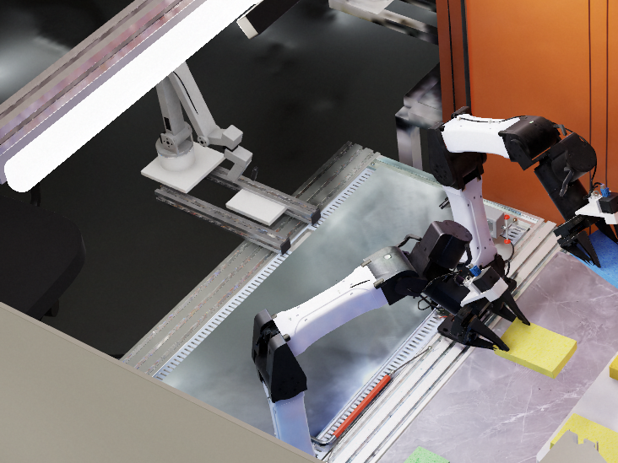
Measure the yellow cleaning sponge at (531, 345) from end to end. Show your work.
Real span ≈ 12.2 cm
Edge pixels: (503, 334), (568, 361)
Span in the image = √((568 - 503)² + (361 - 334)²) = 70 px
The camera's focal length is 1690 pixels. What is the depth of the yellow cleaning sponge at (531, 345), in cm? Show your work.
Depth = focal length · real span / span in the image = 1690 · 12.2 / 70 = 294.5 cm
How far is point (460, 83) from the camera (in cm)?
347.4
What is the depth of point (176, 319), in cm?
346.0
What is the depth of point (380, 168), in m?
3.76
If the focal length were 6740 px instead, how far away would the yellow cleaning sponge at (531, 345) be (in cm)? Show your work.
Depth = focal length · real span / span in the image = 6740 · 12.2 / 70 = 1174.7 cm
